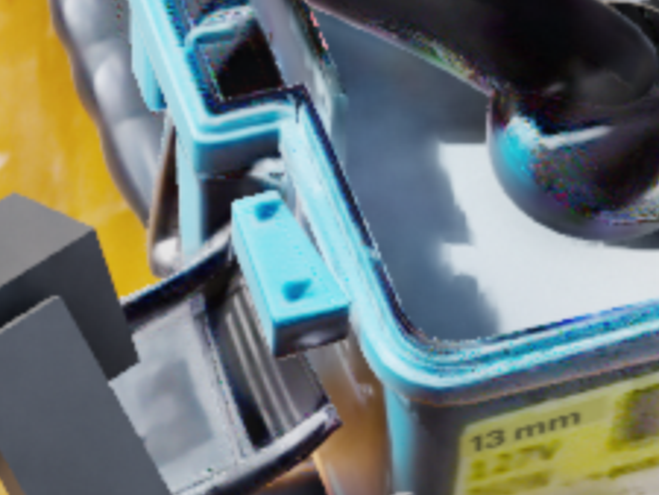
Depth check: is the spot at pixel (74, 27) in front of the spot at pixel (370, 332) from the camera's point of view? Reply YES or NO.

NO.

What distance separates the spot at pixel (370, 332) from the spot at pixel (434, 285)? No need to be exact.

7 cm.

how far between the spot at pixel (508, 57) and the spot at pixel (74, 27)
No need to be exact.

11 cm.

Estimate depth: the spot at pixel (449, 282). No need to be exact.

69 cm.

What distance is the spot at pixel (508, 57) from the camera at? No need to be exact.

69 cm.

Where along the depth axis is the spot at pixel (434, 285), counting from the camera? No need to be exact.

69 cm.

